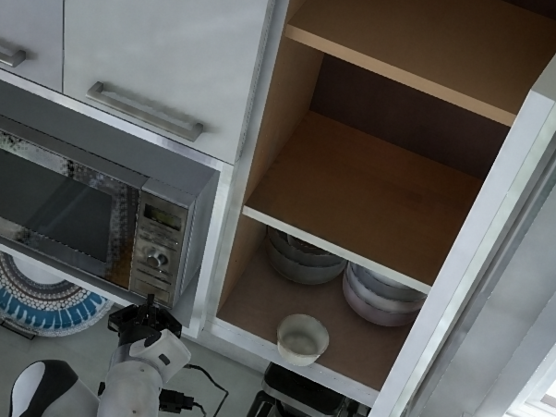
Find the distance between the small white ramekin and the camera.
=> That's 1.45 m.
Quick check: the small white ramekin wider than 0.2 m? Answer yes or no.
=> No
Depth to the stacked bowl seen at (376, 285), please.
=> 1.45 m.
